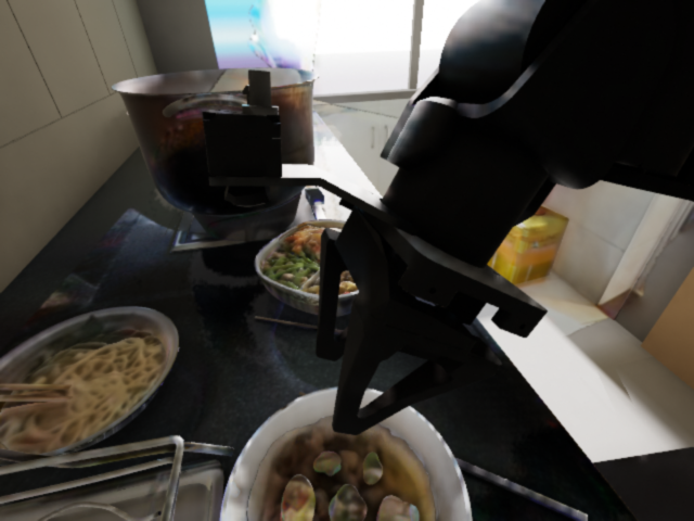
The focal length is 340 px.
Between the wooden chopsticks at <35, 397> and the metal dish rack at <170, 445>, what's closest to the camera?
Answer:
the metal dish rack
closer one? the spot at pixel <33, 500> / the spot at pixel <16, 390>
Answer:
the spot at pixel <33, 500>
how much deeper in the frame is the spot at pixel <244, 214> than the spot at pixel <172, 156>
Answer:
8.4 centimetres
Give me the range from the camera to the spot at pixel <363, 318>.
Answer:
12.2 centimetres
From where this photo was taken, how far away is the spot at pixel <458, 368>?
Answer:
13.7 centimetres
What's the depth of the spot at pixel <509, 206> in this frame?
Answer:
13.3 centimetres
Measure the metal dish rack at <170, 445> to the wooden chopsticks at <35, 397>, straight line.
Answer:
15.1 centimetres
